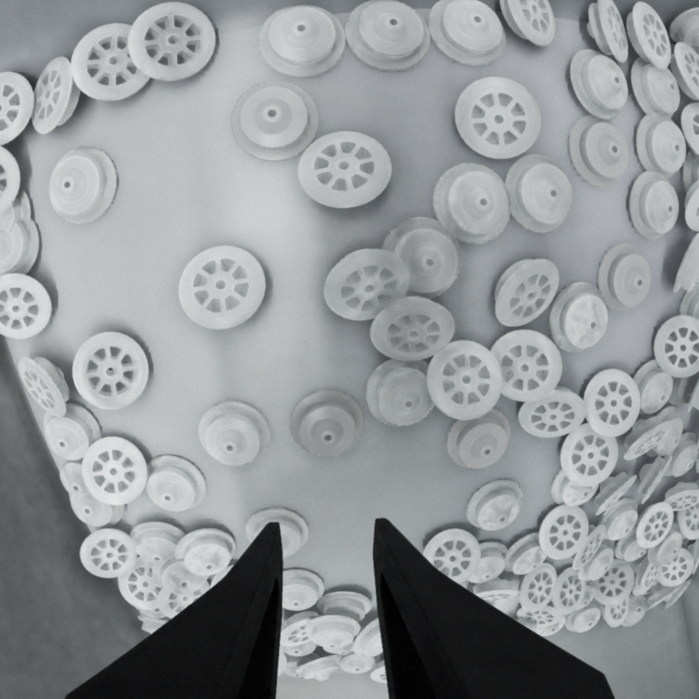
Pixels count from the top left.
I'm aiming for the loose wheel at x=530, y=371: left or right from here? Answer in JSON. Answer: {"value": "right"}
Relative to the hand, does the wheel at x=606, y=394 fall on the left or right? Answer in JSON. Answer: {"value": "right"}
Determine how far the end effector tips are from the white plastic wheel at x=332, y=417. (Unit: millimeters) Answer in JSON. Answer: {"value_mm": 52}
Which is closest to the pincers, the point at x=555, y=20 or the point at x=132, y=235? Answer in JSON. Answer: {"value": "point at x=132, y=235"}
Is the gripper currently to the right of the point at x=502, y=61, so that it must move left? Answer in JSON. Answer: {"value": false}
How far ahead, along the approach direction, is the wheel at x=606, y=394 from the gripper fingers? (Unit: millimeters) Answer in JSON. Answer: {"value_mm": 52}
